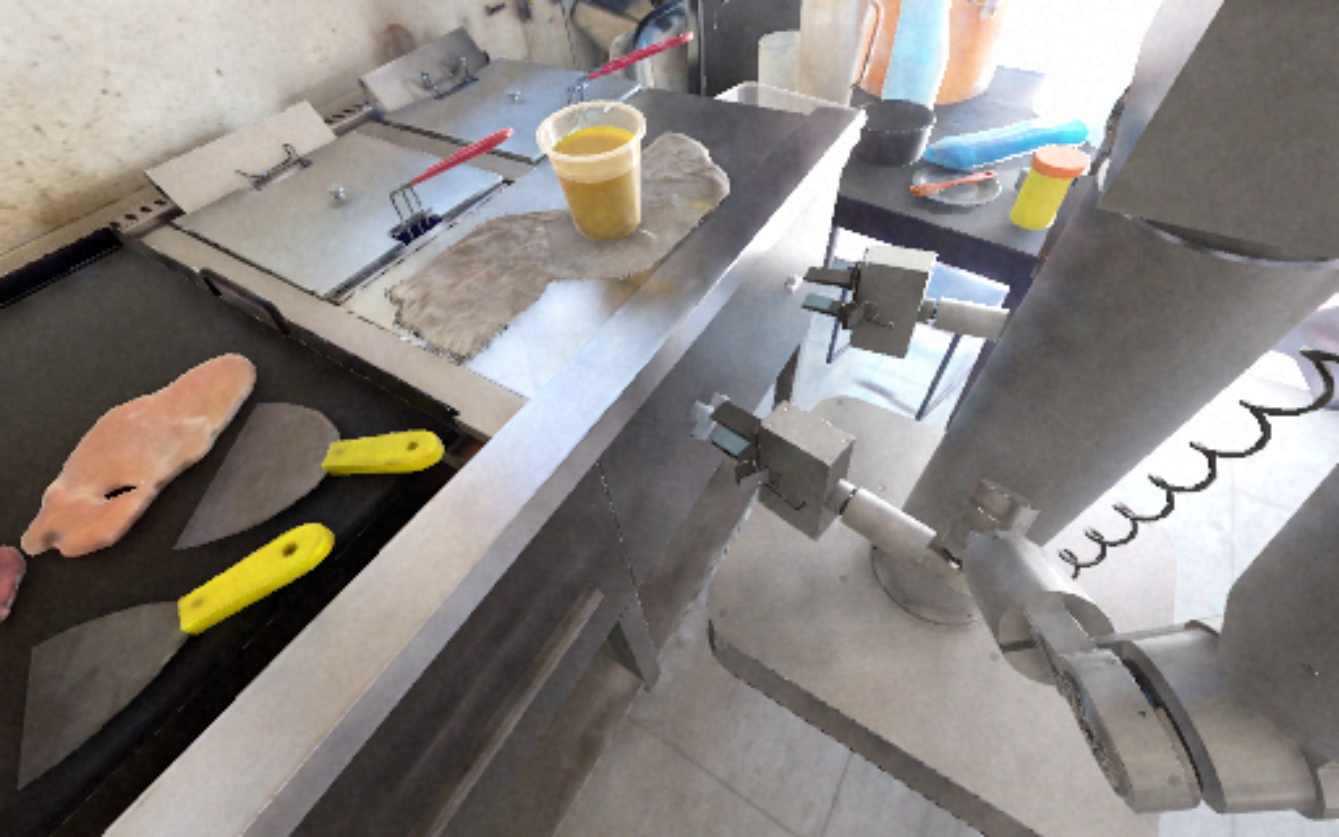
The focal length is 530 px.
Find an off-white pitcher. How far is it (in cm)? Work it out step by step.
Location: (822, 24)
Edges: (797, 48), (872, 54)
Span in pixels = √((872 - 797)² + (54 - 48)²) = 75 px
Physical span ≈ 13.7 cm
Depth = focal length × physical span / span in pixels = 530 × 13.7 / 75 = 96.8 cm
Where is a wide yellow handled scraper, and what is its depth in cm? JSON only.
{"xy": [288, 461], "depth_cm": 44.2}
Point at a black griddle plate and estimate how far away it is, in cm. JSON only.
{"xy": [121, 302], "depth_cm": 60.6}
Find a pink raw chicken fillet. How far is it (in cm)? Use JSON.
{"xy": [200, 409], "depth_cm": 47.8}
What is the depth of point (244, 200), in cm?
72.3
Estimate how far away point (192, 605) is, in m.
0.361
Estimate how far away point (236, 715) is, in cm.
31.3
